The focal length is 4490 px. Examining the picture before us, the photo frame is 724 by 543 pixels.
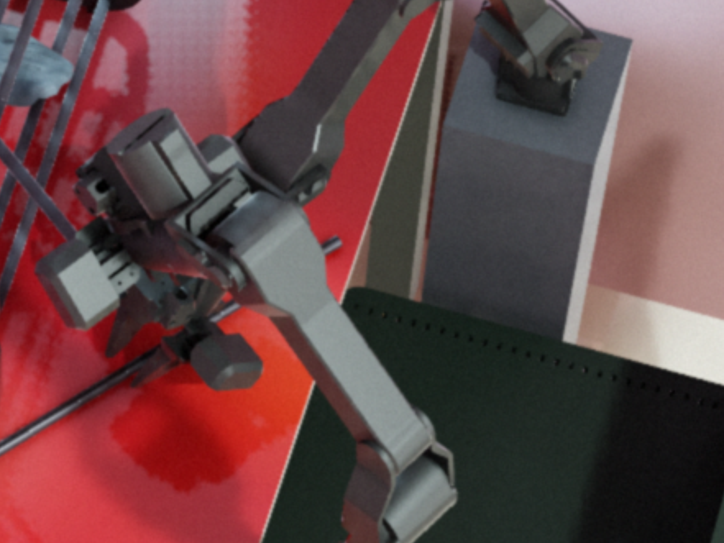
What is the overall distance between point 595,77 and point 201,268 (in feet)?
2.799

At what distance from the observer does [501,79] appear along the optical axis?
4.018m

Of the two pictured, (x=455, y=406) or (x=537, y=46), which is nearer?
(x=537, y=46)

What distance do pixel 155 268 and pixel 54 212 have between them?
194 millimetres

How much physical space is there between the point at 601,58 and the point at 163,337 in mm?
527

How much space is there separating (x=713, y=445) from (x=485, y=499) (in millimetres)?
223

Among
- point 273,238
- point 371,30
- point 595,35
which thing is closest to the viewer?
point 273,238

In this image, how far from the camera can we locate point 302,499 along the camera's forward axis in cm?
413.1

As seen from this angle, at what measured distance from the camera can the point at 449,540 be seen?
162.12 inches

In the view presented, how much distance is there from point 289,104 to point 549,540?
61.2 centimetres

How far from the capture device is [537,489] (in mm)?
4149

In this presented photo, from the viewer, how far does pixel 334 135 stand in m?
3.717

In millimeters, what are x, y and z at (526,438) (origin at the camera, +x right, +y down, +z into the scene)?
(153, 156, 4175)

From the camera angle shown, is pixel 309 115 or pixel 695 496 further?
pixel 695 496

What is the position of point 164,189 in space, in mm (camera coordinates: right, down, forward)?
(-144, -60, 3289)

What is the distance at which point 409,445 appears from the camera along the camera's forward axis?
10.869 feet

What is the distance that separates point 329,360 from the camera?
3285 millimetres

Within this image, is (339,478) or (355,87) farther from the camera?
(339,478)

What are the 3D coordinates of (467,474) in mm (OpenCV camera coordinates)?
(97, 188, 4153)

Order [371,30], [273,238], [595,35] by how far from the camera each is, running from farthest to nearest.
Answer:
1. [595,35]
2. [371,30]
3. [273,238]

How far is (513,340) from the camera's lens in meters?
4.227

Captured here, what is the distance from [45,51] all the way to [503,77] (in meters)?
0.451

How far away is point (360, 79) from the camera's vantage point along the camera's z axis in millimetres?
3688
